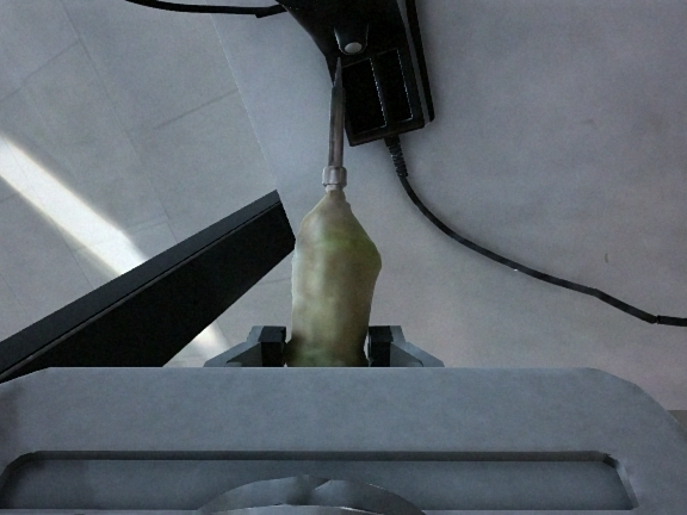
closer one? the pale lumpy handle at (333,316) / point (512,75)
The pale lumpy handle at (333,316).
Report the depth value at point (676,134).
26.2 cm.
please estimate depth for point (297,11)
23.2 cm.
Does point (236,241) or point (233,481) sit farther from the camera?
Point (236,241).
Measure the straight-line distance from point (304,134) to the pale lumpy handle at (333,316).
22.5 cm.
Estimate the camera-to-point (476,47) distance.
27.8 cm.
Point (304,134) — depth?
34.7 cm.
